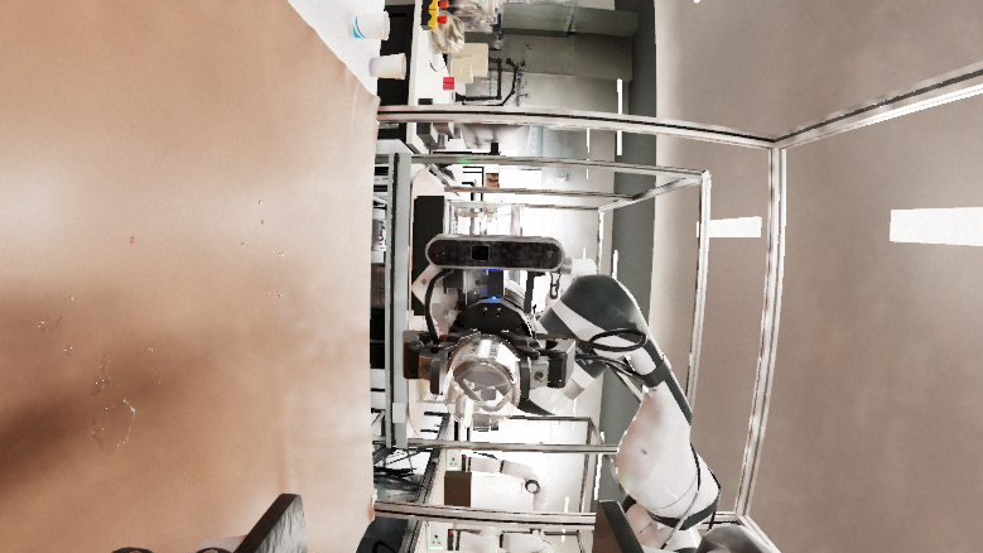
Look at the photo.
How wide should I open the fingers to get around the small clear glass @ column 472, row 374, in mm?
About 42 mm
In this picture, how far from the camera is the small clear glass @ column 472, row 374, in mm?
About 287 mm
